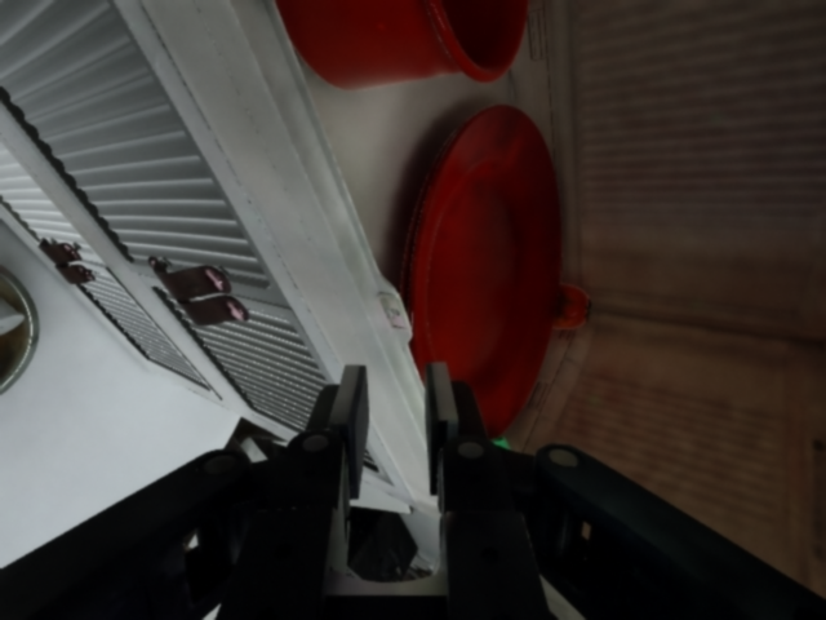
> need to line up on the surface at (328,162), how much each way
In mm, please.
Left: 28 millimetres, then up: 70 millimetres.
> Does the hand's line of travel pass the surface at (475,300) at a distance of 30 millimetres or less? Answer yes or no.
No.
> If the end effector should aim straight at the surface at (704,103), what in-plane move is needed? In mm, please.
Right: 224 millimetres, then up: 119 millimetres.
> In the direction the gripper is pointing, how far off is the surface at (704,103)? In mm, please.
223 millimetres.
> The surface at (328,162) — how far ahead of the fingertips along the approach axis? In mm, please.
49 millimetres.
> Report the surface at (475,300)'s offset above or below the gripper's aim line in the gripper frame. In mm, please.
Down: 32 millimetres.
